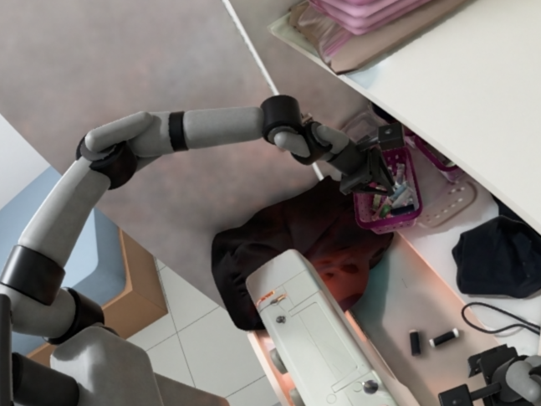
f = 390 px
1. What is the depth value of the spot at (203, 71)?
69.0 cm
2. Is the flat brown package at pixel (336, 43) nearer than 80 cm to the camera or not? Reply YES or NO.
YES
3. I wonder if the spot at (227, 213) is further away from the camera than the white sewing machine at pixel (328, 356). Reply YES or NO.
YES
